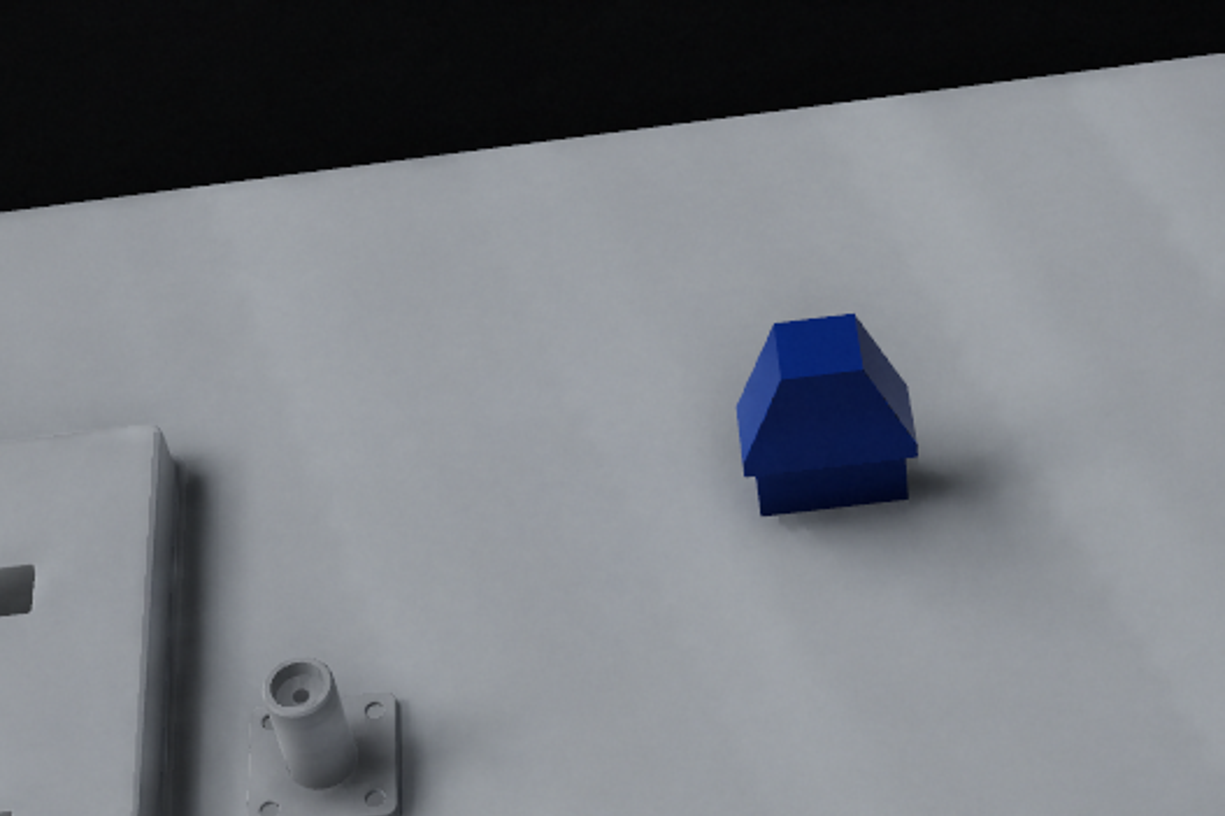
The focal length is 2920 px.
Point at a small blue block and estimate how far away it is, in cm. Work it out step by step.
Location: (814, 405)
Endpoints: (737, 423), (911, 403)
Apparent size = sqrt((911 - 737)^2 + (423 - 403)^2) = 175 px
Physical size: about 2.1 cm
Depth = focal length * physical size / apparent size = 2920 * 2.1 / 175 = 35.0 cm
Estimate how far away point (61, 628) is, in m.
0.35
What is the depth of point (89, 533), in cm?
36.1
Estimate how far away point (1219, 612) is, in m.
0.34
